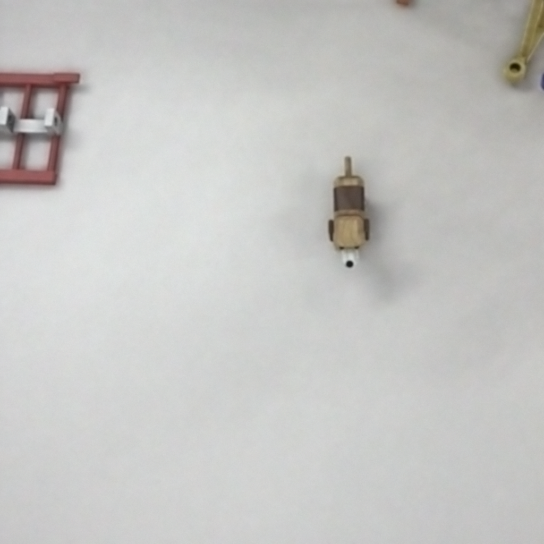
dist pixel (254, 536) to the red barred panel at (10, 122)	33cm
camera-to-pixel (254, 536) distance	60cm
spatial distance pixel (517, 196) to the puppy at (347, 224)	13cm
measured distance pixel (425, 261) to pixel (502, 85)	14cm
